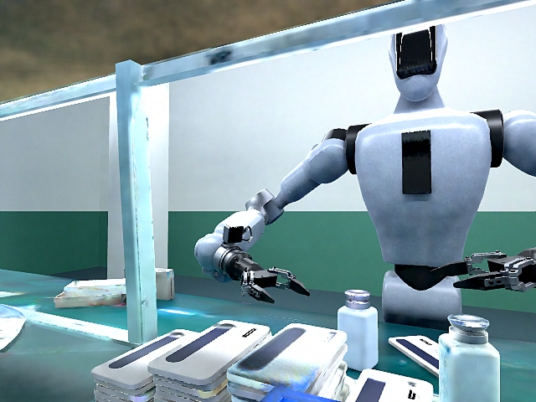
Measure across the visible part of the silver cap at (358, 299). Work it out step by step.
Physical size ≈ 3.8 cm
Edge pixels: (345, 299), (368, 299)
Apparent size = 368 − 345 = 23 px
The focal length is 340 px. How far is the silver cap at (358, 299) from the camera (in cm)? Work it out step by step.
Depth = focal length × physical size / apparent size = 340 × 3.8 / 23 = 56.2 cm
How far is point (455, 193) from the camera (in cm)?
72.9
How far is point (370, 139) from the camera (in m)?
0.815
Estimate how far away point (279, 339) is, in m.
0.410
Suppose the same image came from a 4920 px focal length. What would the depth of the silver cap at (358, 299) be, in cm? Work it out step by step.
Depth = focal length × physical size / apparent size = 4920 × 3.8 / 23 = 812.9 cm
